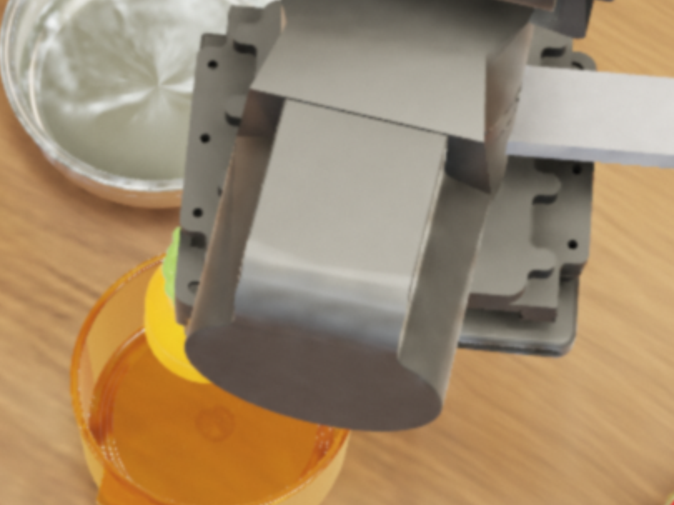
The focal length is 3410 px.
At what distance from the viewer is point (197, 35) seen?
1072mm

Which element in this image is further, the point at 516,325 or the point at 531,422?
the point at 531,422

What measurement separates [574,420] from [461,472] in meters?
0.038

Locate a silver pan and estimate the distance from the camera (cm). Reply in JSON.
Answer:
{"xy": [110, 0], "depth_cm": 107.6}

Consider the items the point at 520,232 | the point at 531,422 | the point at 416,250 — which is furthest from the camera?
the point at 531,422

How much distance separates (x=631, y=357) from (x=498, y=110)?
0.908 ft

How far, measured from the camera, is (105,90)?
106.4cm

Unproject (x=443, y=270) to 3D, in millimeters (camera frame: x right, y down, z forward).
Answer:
(23, 4, 721)

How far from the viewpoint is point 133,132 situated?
41.67 inches

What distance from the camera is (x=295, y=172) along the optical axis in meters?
0.701

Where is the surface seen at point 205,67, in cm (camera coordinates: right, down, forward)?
(-3.3, -4.6, 85.0)

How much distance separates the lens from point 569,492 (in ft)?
3.339

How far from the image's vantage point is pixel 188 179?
2.751 ft

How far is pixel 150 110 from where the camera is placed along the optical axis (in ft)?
3.483

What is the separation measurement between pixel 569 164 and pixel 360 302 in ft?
0.531

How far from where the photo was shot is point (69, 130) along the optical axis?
1.058 m

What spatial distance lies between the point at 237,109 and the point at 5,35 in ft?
0.710

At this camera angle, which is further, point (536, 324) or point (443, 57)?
point (536, 324)
